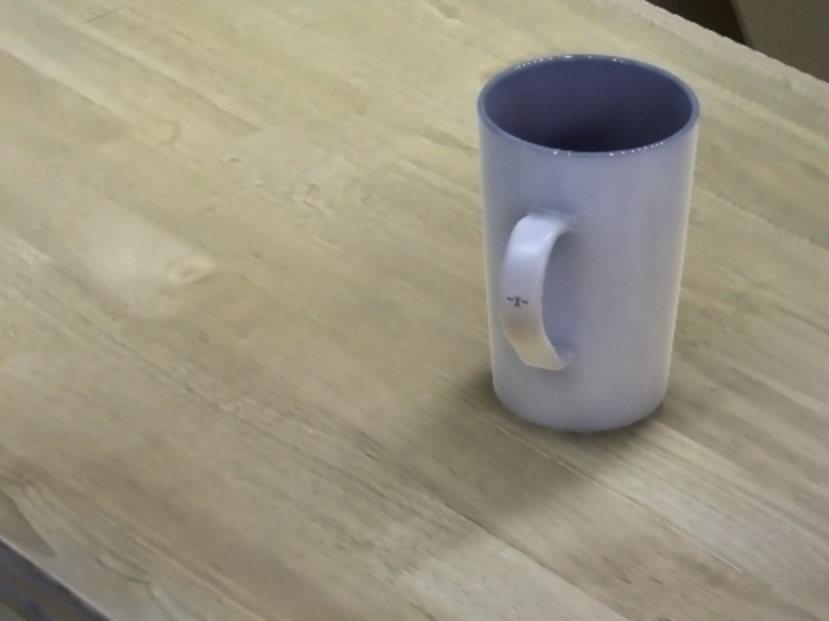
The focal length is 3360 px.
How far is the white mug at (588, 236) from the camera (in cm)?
131.0
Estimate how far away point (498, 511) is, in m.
1.261
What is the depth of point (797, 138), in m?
1.527
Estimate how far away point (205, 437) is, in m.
1.305
